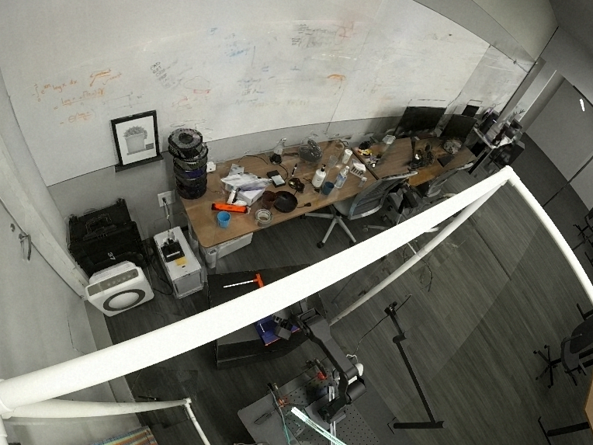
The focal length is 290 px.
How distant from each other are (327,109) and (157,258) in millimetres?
1845

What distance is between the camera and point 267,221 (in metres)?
1.72

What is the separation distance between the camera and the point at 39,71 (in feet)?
2.55

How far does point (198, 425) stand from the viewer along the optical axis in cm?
150.1

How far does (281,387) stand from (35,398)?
107.9 cm

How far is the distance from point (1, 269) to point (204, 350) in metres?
1.47

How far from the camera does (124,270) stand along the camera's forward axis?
1.60 m

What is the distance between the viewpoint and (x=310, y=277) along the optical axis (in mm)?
340

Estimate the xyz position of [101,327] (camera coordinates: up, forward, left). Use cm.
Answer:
(-78.5, 169.1, 146.1)

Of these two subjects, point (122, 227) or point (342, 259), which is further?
point (122, 227)

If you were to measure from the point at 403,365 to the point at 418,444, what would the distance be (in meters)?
0.76

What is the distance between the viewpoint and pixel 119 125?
50.39 inches

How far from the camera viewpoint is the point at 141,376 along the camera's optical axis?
1602 mm

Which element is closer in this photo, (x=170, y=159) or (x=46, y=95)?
(x=46, y=95)

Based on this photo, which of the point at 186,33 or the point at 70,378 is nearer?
the point at 70,378

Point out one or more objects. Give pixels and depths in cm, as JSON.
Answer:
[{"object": "air purifier", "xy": [105, 287], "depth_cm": 147.7}, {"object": "filament spool", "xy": [189, 165], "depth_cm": 151.7}, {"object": "chair", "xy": [375, 192], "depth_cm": 214.4}]

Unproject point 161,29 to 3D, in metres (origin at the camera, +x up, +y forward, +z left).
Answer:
(0.901, 1.020, 0.634)

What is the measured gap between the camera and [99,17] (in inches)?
31.16
